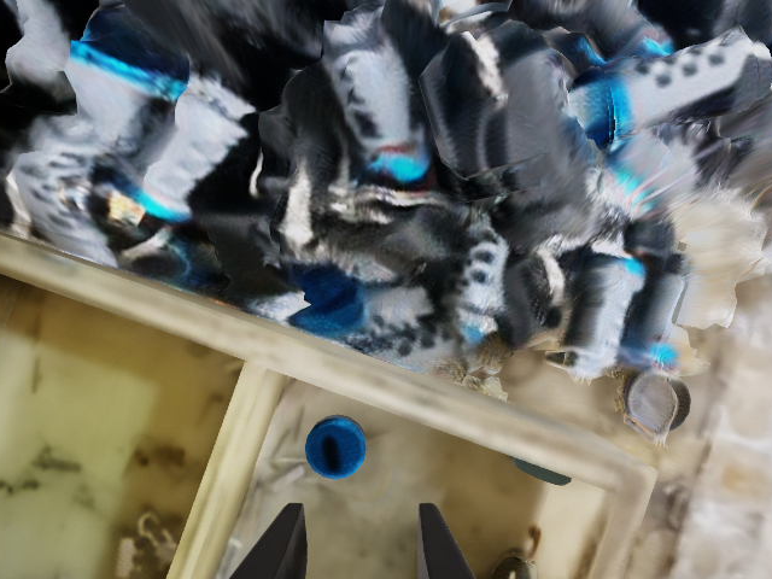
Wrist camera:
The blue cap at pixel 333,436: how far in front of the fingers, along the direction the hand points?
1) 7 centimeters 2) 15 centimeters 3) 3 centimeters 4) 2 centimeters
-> 3)
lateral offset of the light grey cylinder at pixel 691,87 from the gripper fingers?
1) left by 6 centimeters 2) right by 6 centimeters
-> 2)
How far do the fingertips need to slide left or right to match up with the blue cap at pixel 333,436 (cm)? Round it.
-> Left by 1 centimeter
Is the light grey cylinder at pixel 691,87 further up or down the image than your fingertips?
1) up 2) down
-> 1)
